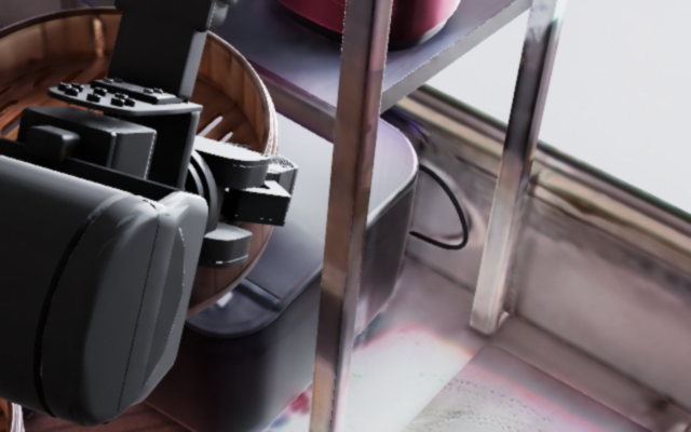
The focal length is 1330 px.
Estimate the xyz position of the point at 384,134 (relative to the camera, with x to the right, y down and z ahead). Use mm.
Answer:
(42, -87, 1416)

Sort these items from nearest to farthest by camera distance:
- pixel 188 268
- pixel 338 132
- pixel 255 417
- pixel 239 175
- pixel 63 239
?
pixel 63 239 → pixel 188 268 → pixel 239 175 → pixel 338 132 → pixel 255 417

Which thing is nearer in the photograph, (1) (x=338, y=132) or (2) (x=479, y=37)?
(1) (x=338, y=132)

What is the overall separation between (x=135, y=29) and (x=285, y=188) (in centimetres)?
17.7

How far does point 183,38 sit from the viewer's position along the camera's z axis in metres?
0.561

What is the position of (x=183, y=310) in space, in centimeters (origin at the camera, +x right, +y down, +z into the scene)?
(-5.8, 3.4, 47.3)

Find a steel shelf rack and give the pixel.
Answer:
[317,96]

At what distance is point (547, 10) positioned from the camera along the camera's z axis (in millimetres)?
1210

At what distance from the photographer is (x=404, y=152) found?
139.9 cm

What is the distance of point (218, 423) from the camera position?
1323 millimetres

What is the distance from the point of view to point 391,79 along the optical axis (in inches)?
42.53

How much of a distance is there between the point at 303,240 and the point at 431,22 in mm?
285

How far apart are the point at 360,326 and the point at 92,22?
687 millimetres

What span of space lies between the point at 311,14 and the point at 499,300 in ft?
1.641

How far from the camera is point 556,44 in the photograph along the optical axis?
125.1cm

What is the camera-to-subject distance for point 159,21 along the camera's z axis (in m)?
0.563

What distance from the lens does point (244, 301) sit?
4.030ft

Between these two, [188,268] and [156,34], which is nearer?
[188,268]
